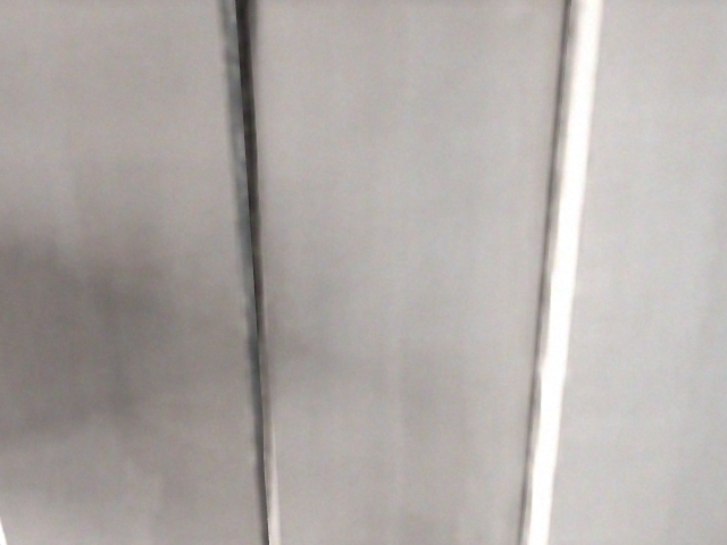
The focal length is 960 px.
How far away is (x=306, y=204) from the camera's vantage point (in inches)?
3.05

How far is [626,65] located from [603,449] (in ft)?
0.12

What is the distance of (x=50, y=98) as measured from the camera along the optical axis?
69 millimetres

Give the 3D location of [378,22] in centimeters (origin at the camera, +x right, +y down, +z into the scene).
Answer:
(0.1, -1.9, 7.1)

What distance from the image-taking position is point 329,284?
81mm

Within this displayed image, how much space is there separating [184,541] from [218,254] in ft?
0.10

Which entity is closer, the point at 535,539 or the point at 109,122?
the point at 109,122

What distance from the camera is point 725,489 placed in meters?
0.09

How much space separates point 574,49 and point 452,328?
0.085 ft

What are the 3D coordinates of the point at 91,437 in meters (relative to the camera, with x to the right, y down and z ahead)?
(-0.024, 0.015, 0.085)

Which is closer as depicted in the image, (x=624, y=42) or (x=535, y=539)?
(x=624, y=42)

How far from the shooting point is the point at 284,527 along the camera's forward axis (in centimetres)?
9.2

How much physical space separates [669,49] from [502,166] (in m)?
0.01

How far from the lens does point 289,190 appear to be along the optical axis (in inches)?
3.02

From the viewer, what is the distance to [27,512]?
89 millimetres

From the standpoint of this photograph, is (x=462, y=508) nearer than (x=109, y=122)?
No

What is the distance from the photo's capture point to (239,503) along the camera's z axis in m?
0.09

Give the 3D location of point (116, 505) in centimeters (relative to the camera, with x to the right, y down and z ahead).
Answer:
(-2.3, 2.2, 9.0)

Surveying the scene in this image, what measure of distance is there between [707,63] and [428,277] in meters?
0.03

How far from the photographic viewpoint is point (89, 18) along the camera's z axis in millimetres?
67
